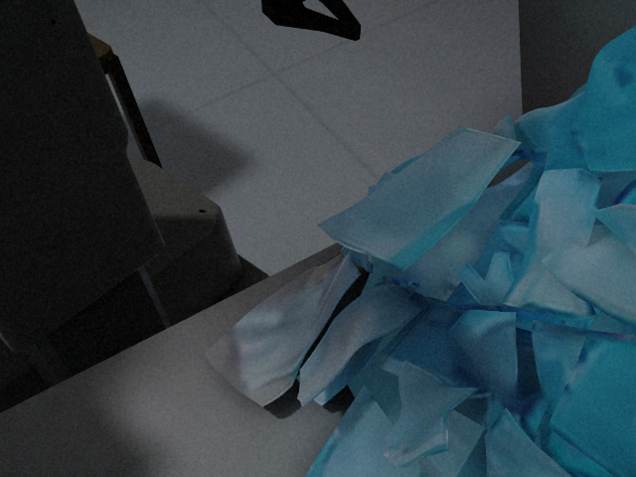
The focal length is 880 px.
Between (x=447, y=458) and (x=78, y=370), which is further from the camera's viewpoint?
(x=78, y=370)

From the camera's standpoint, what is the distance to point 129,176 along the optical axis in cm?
75.4

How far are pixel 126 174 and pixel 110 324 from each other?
0.163 meters

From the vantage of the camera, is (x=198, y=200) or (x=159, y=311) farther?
(x=198, y=200)

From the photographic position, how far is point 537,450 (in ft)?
1.103

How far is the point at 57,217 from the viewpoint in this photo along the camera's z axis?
0.721m

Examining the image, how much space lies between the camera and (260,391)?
0.412 m

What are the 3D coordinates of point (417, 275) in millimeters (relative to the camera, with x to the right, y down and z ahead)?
(49, 18, 432)

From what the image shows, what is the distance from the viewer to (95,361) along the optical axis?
2.760 feet

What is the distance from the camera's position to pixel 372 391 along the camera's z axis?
408mm

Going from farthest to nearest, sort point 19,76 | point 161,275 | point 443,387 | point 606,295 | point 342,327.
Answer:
point 161,275
point 19,76
point 342,327
point 443,387
point 606,295

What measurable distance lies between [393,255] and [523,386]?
0.074 meters

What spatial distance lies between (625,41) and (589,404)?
6.59 inches

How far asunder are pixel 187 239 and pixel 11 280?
0.369 meters

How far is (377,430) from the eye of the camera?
37.9cm

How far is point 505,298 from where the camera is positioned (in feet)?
1.103

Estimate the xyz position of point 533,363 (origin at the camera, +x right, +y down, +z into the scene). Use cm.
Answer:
(8.9, 5.1, 36.5)
